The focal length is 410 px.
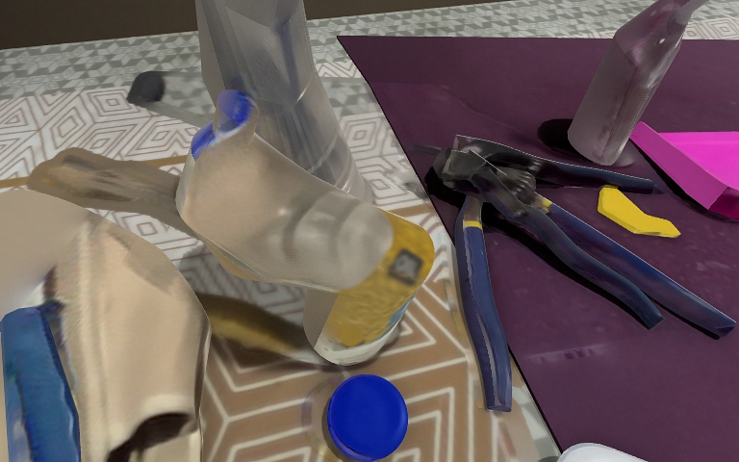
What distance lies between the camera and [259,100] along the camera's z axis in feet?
0.753

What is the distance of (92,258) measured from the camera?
0.221 m

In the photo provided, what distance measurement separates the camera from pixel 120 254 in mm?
220

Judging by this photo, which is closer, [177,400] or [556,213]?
[177,400]

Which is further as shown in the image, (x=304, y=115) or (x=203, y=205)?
(x=304, y=115)

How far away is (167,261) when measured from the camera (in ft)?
0.730

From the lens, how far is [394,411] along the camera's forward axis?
214 millimetres

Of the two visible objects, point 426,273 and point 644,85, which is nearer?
point 426,273

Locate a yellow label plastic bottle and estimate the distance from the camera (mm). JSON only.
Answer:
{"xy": [275, 237], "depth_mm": 199}

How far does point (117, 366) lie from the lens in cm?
20.3

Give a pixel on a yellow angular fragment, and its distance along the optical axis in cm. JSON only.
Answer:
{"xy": [617, 202], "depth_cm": 32.2}

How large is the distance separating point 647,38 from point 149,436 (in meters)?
0.397

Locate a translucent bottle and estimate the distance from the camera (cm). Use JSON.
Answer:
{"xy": [610, 95], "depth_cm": 32.1}

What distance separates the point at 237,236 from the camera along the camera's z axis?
20.1 cm

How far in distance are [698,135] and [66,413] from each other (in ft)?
1.706

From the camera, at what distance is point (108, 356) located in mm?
204

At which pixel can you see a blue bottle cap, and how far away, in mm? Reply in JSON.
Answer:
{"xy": [371, 435], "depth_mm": 206}

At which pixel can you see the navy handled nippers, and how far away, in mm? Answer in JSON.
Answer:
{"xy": [613, 279], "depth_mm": 263}

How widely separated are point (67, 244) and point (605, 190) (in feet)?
1.239

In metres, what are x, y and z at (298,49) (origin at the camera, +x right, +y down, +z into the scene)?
(-0.046, -0.117, 0.263)

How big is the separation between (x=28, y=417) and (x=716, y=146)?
52.9 centimetres

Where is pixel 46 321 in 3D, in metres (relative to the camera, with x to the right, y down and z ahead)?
(-0.169, 0.048, 0.213)
